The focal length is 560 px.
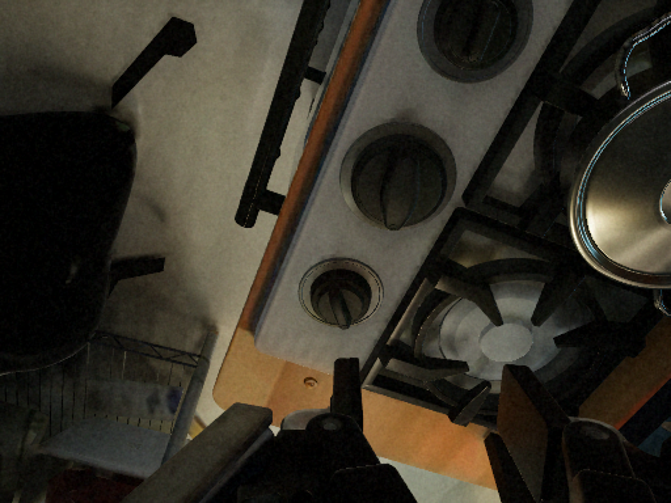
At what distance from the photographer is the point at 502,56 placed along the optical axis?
0.243 metres

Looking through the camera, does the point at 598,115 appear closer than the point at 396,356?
Yes

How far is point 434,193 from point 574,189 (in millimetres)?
70

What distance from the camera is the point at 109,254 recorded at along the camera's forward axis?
3.102 ft

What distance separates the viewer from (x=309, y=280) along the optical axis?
0.322 m

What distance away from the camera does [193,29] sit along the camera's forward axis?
813 millimetres

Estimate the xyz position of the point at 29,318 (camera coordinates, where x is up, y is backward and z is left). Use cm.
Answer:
(-11.1, -91.2, 50.1)

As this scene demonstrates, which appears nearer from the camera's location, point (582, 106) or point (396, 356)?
point (582, 106)

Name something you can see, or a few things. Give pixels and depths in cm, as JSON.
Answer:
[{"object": "stove knob", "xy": [345, 287], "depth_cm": 31.0}, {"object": "black bar", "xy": [260, 195], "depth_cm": 38.2}, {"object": "silver pot", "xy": [625, 88], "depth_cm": 20.8}]

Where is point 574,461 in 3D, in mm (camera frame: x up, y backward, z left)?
(-41, -109, -47)

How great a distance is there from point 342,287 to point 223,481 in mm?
212

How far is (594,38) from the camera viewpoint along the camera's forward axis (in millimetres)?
246

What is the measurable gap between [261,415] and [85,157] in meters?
0.776

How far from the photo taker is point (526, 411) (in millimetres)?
144

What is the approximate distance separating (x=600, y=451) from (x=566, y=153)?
16.5cm

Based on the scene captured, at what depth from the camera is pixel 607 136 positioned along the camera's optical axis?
0.705 ft

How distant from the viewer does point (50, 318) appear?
928 millimetres

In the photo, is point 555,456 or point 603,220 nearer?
point 555,456
